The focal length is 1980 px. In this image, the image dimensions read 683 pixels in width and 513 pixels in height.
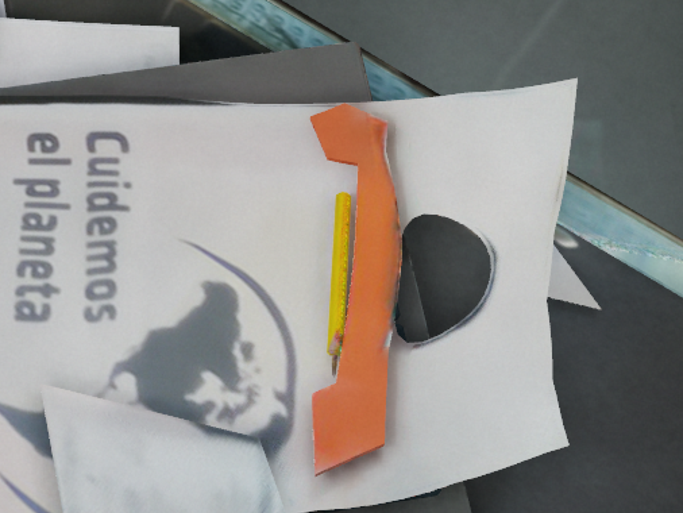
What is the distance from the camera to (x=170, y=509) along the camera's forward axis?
673mm

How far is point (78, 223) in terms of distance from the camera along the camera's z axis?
730 millimetres

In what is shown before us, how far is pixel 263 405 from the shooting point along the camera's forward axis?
2.299ft

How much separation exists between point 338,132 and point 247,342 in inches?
3.70

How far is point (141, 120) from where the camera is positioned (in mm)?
755

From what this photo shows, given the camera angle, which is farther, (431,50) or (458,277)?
(431,50)

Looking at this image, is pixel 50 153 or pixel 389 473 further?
pixel 50 153

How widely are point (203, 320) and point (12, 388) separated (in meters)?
0.073

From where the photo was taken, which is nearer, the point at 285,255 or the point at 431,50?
the point at 285,255

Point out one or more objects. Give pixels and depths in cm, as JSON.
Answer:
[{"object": "orange flat strip", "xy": [373, 307], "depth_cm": 71.9}, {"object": "small whitish paper", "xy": [215, 512], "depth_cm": 67.6}, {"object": "thin yellow stick", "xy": [340, 224], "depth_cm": 73.4}]

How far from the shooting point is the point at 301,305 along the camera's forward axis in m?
0.723

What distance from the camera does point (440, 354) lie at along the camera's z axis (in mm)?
711

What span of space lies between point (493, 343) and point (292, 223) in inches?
3.51

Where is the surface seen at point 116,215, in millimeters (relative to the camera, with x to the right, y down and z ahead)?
(-83, -15, 733)

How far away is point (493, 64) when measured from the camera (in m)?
2.087

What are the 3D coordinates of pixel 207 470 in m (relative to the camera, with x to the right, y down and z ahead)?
(-0.046, 0.074, 0.682)

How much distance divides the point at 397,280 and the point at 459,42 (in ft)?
4.578

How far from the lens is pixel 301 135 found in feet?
2.480
